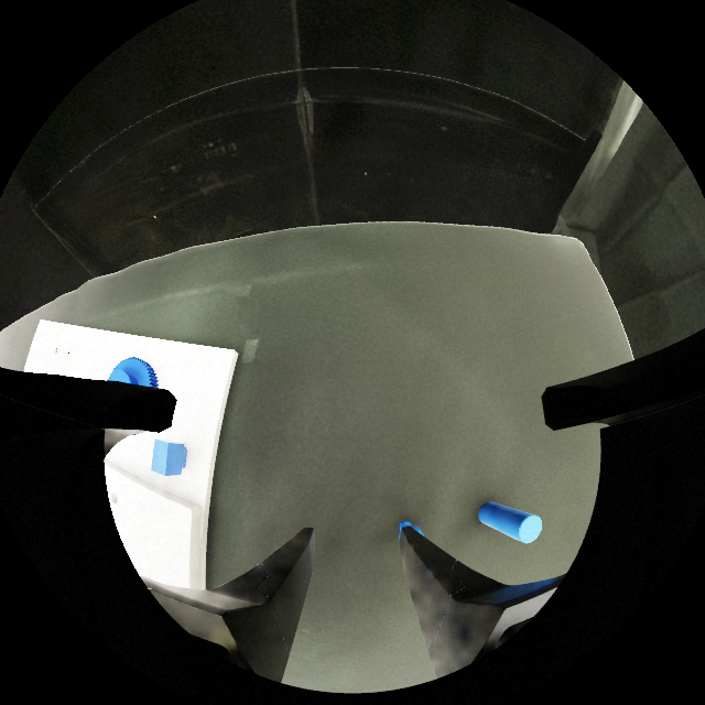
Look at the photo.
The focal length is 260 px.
[request] How far does the blue rectangular block located at <172, 457> lie from the point of view of this shot? Round it. Say it as you would aloud.
[reply] thirteen centimetres
[request] What's the straight distance from the surface at <224, 495> over to the blue rectangular block located at <172, 457>? Round it. Say it as you would aloud.
[reply] four centimetres
[request] At what distance from the camera does the surface at <347, 533> appear? Round it. Say it as you would aloud.
[reply] fourteen centimetres
[request] how far is it the surface at <181, 516> to the small blue cylinder located at <512, 527>
Round it. Say it as you would aloud.
[reply] nineteen centimetres
[request] From this vantage point, how far off is the small blue cylinder located at <512, 527>? Round it. Say it as you would aloud.
[reply] ten centimetres
